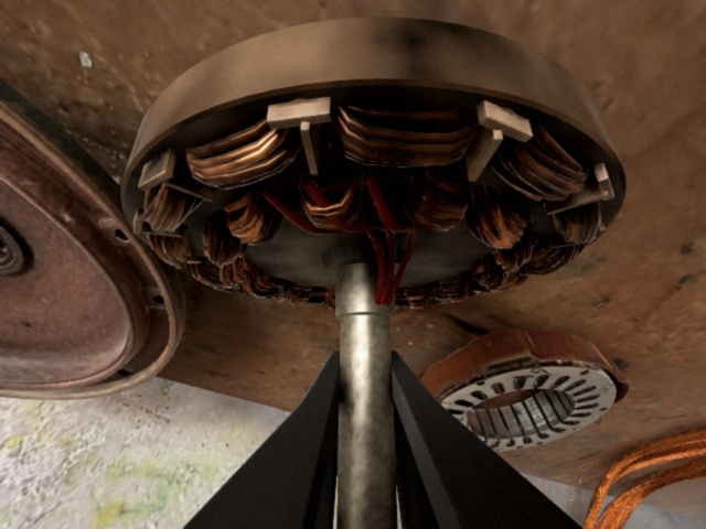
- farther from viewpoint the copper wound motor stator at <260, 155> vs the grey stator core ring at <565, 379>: grey stator core ring
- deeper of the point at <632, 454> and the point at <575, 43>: point at <632, 454>
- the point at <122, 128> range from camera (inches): 4.7
